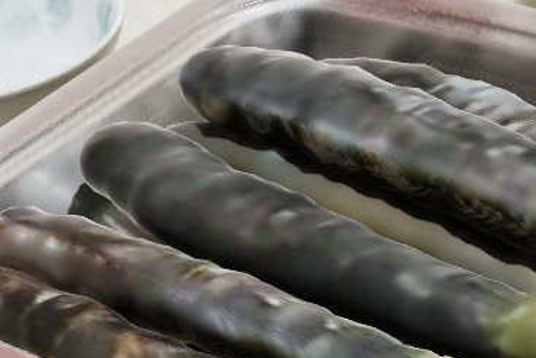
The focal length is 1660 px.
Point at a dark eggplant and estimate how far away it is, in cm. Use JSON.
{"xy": [522, 206], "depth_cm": 50.1}
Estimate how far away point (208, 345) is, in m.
0.504
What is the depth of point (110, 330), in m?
0.515
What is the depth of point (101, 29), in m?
0.731
